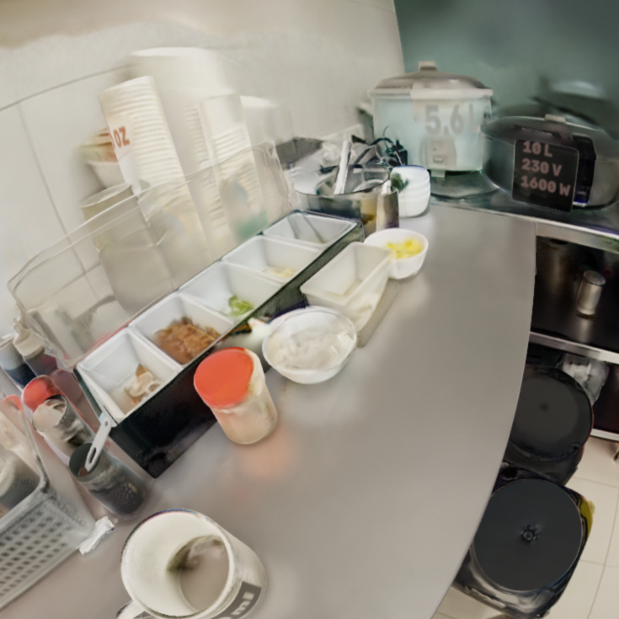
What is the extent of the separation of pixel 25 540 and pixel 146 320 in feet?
1.042

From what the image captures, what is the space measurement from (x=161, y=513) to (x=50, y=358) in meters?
0.308

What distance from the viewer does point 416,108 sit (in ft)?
2.524

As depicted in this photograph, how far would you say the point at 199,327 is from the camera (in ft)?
1.489

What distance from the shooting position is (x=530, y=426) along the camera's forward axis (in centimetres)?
70.5

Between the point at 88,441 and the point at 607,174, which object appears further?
the point at 607,174

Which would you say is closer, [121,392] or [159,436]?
[159,436]

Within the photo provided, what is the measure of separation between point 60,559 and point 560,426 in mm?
1005

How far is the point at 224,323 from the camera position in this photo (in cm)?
40.4

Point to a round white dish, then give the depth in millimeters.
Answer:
(317, 356), 358 millimeters

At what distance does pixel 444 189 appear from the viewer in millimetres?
822

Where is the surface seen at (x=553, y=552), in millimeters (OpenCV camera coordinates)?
(508, 516, 452)

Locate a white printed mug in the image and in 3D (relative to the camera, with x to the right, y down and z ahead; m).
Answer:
[184,562], at (-0.109, 0.237, 0.240)

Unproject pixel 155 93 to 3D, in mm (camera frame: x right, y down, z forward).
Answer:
(-224, -313, 388)

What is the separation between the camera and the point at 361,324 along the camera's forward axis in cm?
42.4

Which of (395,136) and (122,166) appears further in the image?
(395,136)

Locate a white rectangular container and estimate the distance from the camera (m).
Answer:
(182, 335), 0.444 m

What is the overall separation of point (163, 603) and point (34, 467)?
220 millimetres

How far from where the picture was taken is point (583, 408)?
2.261ft

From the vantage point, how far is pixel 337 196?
564 millimetres
